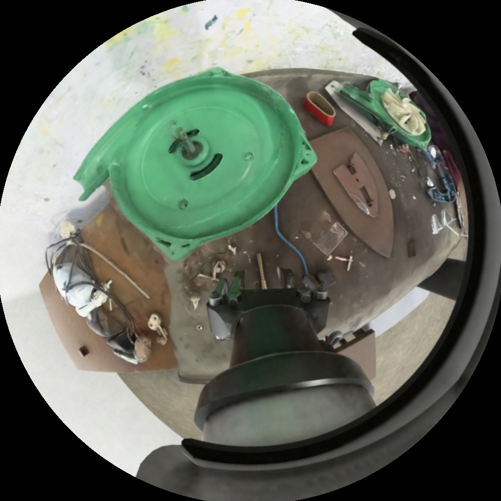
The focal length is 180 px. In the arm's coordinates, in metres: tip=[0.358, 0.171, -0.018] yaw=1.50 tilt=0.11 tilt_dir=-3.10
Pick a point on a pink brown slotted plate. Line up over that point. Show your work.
Pink brown slotted plate: at (364, 177)
Spot straight below the gripper: (260, 265)
Error right in the picture ≈ 0.193 m
Error up in the picture ≈ 0.145 m
Picture right, in the arm's axes = (cos(yaw), sin(yaw)) = (cos(1.50), sin(1.50)) = (0.071, 0.997)
Picture up, in the arm's axes = (-sin(yaw), cos(yaw)) = (-0.997, 0.071)
Move = error right * picture right + error up * picture up = 0.193 * (0.071, 0.997) + 0.145 * (-0.997, 0.071) = (-0.131, 0.203) m
Target = tip + move = (0.358, 0.171) + (-0.131, 0.203) = (0.227, 0.374) m
Distance to move = sqrt((-0.131)^2 + 0.203^2) = 0.242 m
Lined up already (within 0.02 m)? 0.242 >= 0.02, so no
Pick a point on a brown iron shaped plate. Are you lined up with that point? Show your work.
Brown iron shaped plate: at (370, 233)
Spot straight below the gripper: (260, 265)
Error right in the picture ≈ 0.198 m
Error up in the picture ≈ 0.044 m
Picture right, in the arm's axes = (cos(yaw), sin(yaw)) = (cos(1.50), sin(1.50)) = (0.071, 0.997)
Picture up, in the arm's axes = (-sin(yaw), cos(yaw)) = (-0.997, 0.071)
Move = error right * picture right + error up * picture up = 0.198 * (0.071, 0.997) + 0.044 * (-0.997, 0.071) = (-0.030, 0.201) m
Target = tip + move = (0.358, 0.171) + (-0.030, 0.201) = (0.328, 0.372) m
Distance to move = sqrt((-0.030)^2 + 0.201^2) = 0.203 m
Lined up (within 0.02 m)? 0.203 >= 0.02, so no
